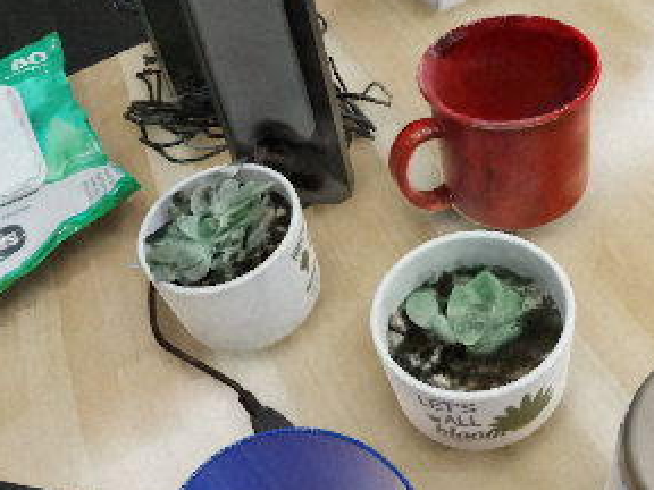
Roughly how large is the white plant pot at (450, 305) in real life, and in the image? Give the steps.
Physical span ≈ 9.1 cm
Opposite edges: (472, 231), (472, 448)
Span in the image = 448 - 231 = 217 px
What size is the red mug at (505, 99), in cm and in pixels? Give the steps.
Physical span ≈ 11.1 cm
Opposite edges: (474, 221), (527, 16)
Span in the image = sqrt((527 - 474)^2 + (221 - 16)^2) = 212 px
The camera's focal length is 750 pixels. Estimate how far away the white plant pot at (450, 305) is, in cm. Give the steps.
Depth = focal length * physical span / span in the image = 750 * 9.1 / 217 = 31.5 cm
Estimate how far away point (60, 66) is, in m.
0.515
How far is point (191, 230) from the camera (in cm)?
33.5
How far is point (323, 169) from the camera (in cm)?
40.0
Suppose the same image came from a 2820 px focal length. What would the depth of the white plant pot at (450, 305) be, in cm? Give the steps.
Depth = focal length * physical span / span in the image = 2820 * 9.1 / 217 = 118.3 cm
